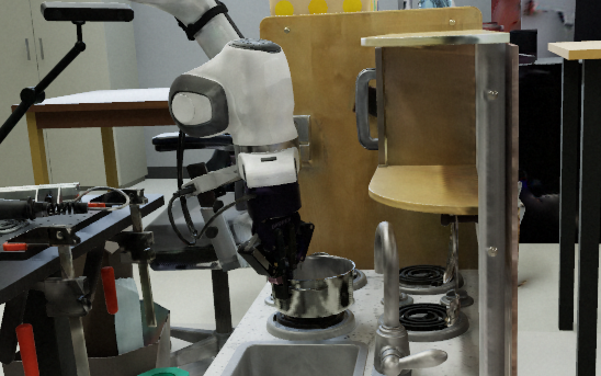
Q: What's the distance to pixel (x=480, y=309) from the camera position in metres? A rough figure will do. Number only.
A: 0.8
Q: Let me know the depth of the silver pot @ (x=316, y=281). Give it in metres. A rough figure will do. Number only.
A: 1.1
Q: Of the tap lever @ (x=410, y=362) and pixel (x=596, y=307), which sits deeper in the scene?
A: pixel (x=596, y=307)
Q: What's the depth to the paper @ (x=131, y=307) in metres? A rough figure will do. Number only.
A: 1.9
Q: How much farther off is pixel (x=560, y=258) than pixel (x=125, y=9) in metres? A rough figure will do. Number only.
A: 1.0
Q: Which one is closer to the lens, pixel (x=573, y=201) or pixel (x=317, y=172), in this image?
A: pixel (x=317, y=172)
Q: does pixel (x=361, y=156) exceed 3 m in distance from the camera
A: Nope
